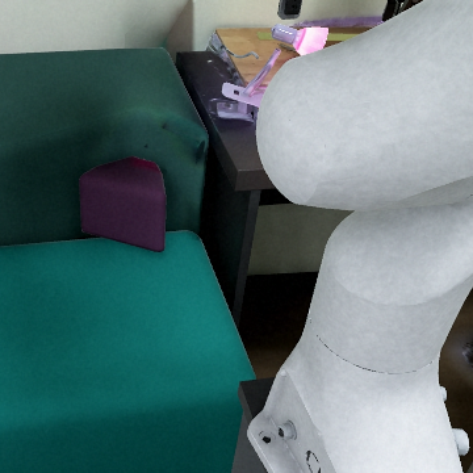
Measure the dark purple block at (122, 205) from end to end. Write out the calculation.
True span: about 15.5 cm
Endpoints: (122, 159), (122, 243)
Span in pixels = 243 - 159 = 84 px
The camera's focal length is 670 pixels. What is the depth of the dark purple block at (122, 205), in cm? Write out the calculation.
Distance from the camera = focal length * true span / span in pixels = 670 * 15.5 / 84 = 123.6 cm
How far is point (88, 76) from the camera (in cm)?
130.0
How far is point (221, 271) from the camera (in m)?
1.287
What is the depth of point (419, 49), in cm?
35.5
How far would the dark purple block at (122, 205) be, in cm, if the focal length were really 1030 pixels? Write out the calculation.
Distance from the camera = focal length * true span / span in pixels = 1030 * 15.5 / 84 = 190.1 cm
